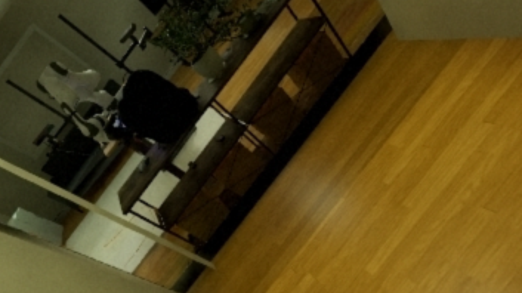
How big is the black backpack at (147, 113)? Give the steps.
Actual span: about 34.6 cm
Edges: (136, 132), (168, 81)
Span in the image = sqrt((168 - 136)^2 + (132 - 81)^2) = 60 px
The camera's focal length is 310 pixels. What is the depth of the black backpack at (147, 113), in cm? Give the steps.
Distance = focal length * actual span / span in the image = 310 * 34.6 / 60 = 178.8 cm
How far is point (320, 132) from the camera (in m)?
2.216
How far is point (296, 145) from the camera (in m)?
2.234
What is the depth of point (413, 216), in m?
1.463
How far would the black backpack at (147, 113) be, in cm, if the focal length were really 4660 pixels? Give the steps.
Distance = focal length * actual span / span in the image = 4660 * 34.6 / 60 = 2687.3 cm
